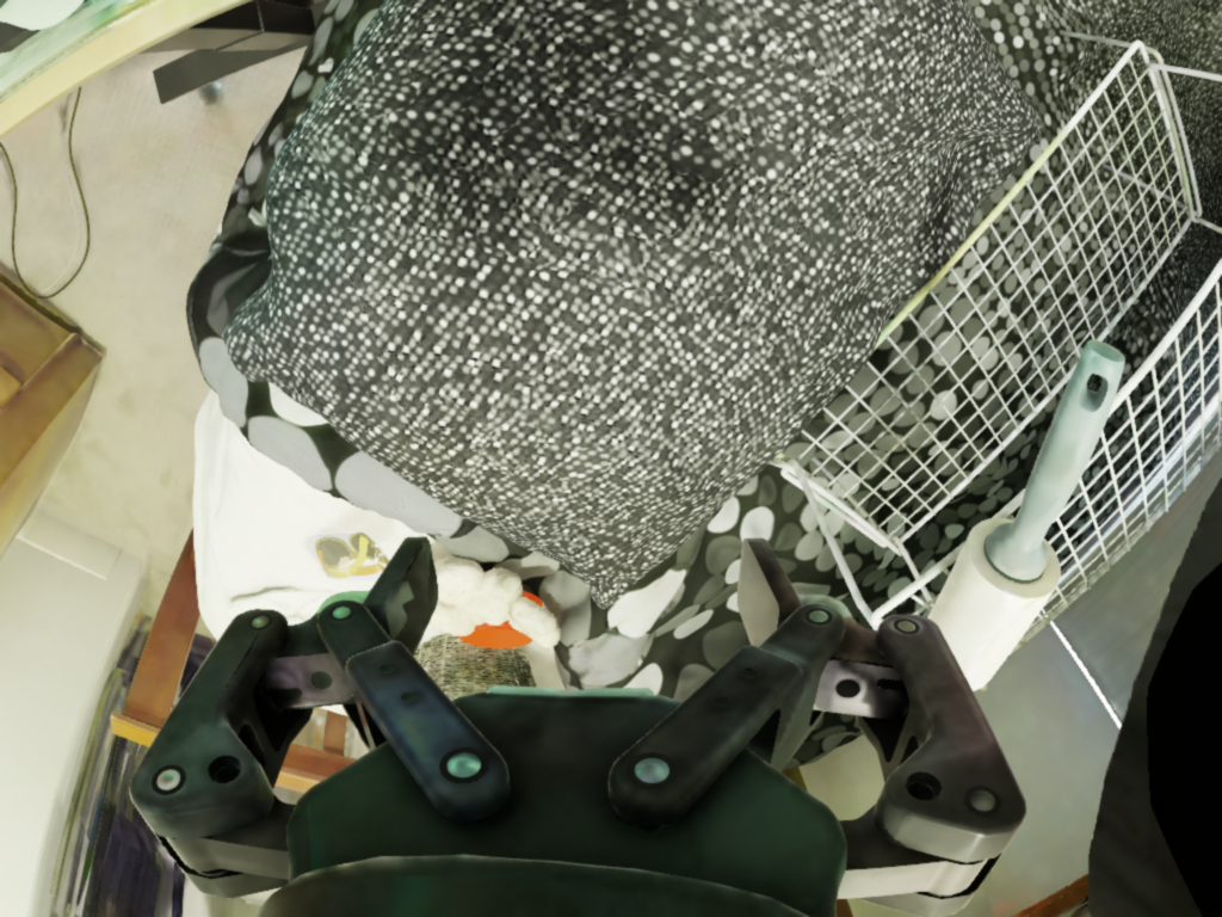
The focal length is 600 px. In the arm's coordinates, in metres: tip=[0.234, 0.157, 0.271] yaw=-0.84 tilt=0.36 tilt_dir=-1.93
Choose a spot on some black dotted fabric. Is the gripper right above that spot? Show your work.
Black dotted fabric: at (569, 246)
Spot straight below the gripper: (536, 291)
Gap right in the image: about 0.021 m
Gap up in the image: about 0.024 m
Image right, in the arm's axes = (cos(yaw), sin(yaw)) = (cos(-0.84), sin(-0.84)) = (0.667, -0.745)
Image up, in the arm's axes = (-sin(yaw), cos(yaw)) = (0.745, 0.667)
Move = gap right * image right + gap up * image up = 0.021 * (0.667, -0.745) + 0.024 * (0.745, 0.667) = (0.032, 0.000) m
Goal = tip + move = (0.234, 0.157) + (0.032, 0.000) = (0.266, 0.157) m
Distance to move = sqrt(0.032^2 + 0.000^2) = 0.032 m
Lined up (within 0.02 m)? 0.032 >= 0.02, so no
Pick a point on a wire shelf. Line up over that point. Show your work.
Wire shelf: at (1192, 308)
Spot straight below the gripper: (536, 291)
Gap right in the image: about 0.382 m
Gap up in the image: about 0.058 m (as if seen from straight overhead; perspective puts the point's pixel below the landing spot)
Image right, in the arm's axes = (cos(yaw), sin(yaw)) = (cos(-0.84), sin(-0.84)) = (0.667, -0.745)
Image up, in the arm's axes = (-sin(yaw), cos(yaw)) = (0.745, 0.667)
Move = gap right * image right + gap up * image up = 0.382 * (0.667, -0.745) + 0.058 * (0.745, 0.667) = (0.298, -0.246) m
Goal = tip + move = (0.234, 0.157) + (0.298, -0.246) = (0.532, -0.089) m
Distance to move = sqrt(0.298^2 + (-0.246)^2) = 0.386 m
Already lined up (within 0.02 m)? 0.386 >= 0.02, so no
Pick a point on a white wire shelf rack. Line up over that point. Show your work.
White wire shelf rack: at (814, 482)
Spot straight below the gripper: (536, 291)
Gap right in the image: about 0.231 m
Gap up in the image: about -0.198 m
Image right, in the arm's axes = (cos(yaw), sin(yaw)) = (cos(-0.84), sin(-0.84)) = (0.667, -0.745)
Image up, in the arm's axes = (-sin(yaw), cos(yaw)) = (0.745, 0.667)
Move = gap right * image right + gap up * image up = 0.231 * (0.667, -0.745) + (-0.198) * (0.745, 0.667) = (0.007, -0.304) m
Goal = tip + move = (0.234, 0.157) + (0.007, -0.304) = (0.241, -0.147) m
Distance to move = sqrt(0.007^2 + (-0.304)^2) = 0.304 m
Already lined up (within 0.02 m)? 0.304 >= 0.02, so no
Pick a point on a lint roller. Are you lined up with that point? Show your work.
Lint roller: at (1006, 554)
Spot straight below the gripper: (536, 291)
Gap right in the image: about 0.230 m
Gap up in the image: about -0.080 m
Image right, in the arm's axes = (cos(yaw), sin(yaw)) = (cos(-0.84), sin(-0.84)) = (0.667, -0.745)
Image up, in the arm's axes = (-sin(yaw), cos(yaw)) = (0.745, 0.667)
Move = gap right * image right + gap up * image up = 0.230 * (0.667, -0.745) + (-0.080) * (0.745, 0.667) = (0.094, -0.225) m
Goal = tip + move = (0.234, 0.157) + (0.094, -0.225) = (0.328, -0.068) m
Distance to move = sqrt(0.094^2 + (-0.225)^2) = 0.244 m
Lined up (within 0.02 m)? 0.244 >= 0.02, so no
